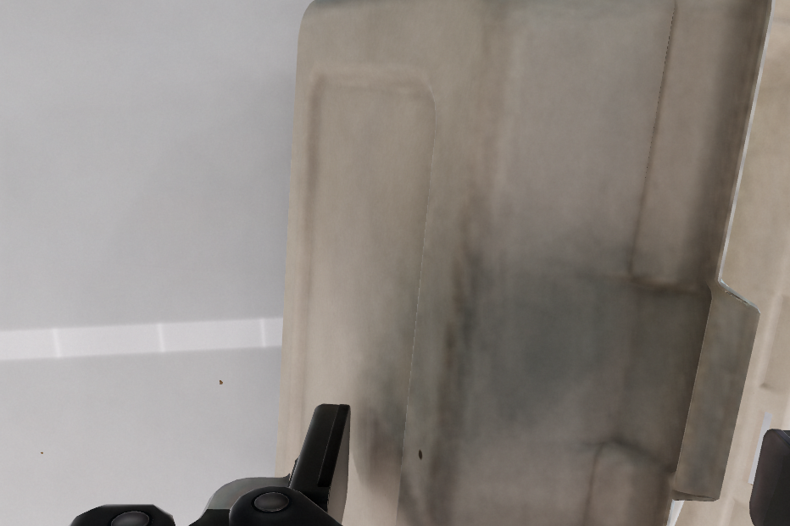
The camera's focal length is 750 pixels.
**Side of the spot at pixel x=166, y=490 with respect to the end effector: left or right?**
Left.

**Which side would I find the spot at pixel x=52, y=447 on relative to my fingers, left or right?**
Left.

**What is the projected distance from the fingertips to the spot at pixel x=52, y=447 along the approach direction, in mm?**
120 mm.

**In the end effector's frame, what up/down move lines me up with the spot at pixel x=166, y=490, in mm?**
Down by 88 mm.

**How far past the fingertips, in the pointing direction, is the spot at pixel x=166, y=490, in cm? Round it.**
12 cm.

